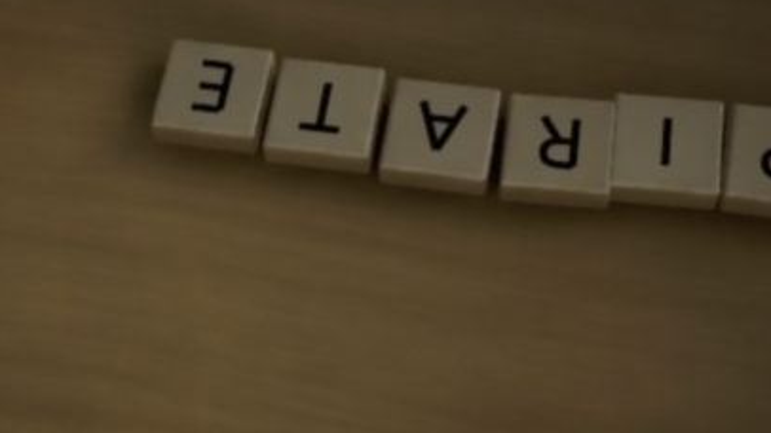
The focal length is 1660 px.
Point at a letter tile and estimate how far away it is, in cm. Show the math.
Location: (437, 149)
Edge pixels: (385, 129), (493, 142)
Span in the image = sqrt((493 - 385)^2 + (142 - 129)^2) = 109 px
True span: about 1.9 cm
Depth = focal length * true span / span in the image = 1660 * 1.9 / 109 = 28.9 cm
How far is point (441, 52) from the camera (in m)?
0.30
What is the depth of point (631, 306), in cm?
28.2
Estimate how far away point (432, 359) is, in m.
0.28
